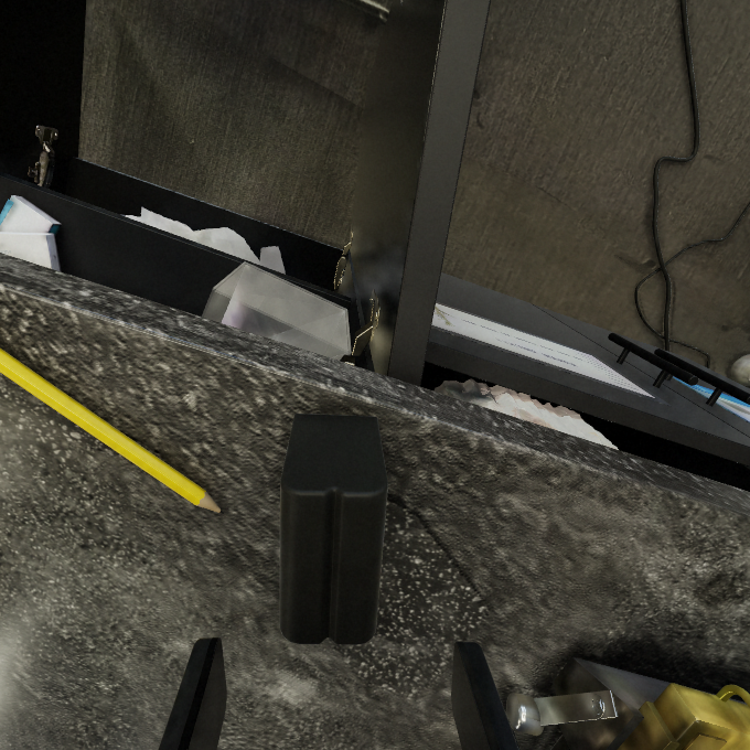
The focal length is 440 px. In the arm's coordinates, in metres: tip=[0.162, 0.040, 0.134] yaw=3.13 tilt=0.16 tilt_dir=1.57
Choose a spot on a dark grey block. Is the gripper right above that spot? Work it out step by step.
Dark grey block: pixel (317, 559)
Going straight down, the gripper lands at: (337, 547)
Offset right in the image ~ -0.008 m
Offset up in the image ~ -0.004 m
Image right, in the arm's axes = (cos(yaw), sin(yaw)) = (cos(3.13), sin(3.13)) = (-1.000, 0.012)
Image up, in the arm's axes = (-sin(yaw), cos(yaw)) = (-0.012, -1.000)
Move = offset right * image right + offset up * image up = -0.008 * (-1.000, 0.012) + (-0.004) * (-0.012, -1.000) = (0.008, 0.004) m
Goal = tip + move = (0.162, 0.040) + (0.008, 0.004) = (0.170, 0.044) m
Length of the move = sqrt(0.008**2 + 0.004**2) = 0.009 m
Lined up (within 0.02 m)? 0.009 < 0.02, so yes
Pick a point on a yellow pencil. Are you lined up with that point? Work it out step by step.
Yellow pencil: pixel (136, 452)
Going straight down, the gripper lands at: (337, 547)
Offset right in the image ~ -0.094 m
Offset up in the image ~ 0.006 m
Image right, in the arm's axes = (cos(yaw), sin(yaw)) = (cos(3.13), sin(3.13)) = (-1.000, 0.012)
Image up, in the arm's axes = (-sin(yaw), cos(yaw)) = (-0.012, -1.000)
Move = offset right * image right + offset up * image up = -0.094 * (-1.000, 0.012) + 0.006 * (-0.012, -1.000) = (0.094, -0.007) m
Goal = tip + move = (0.162, 0.040) + (0.094, -0.007) = (0.256, 0.033) m
Length of the move = sqrt(0.094**2 + (-0.007)**2) = 0.094 m
Lined up (within 0.02 m)? 0.094 >= 0.02, so no
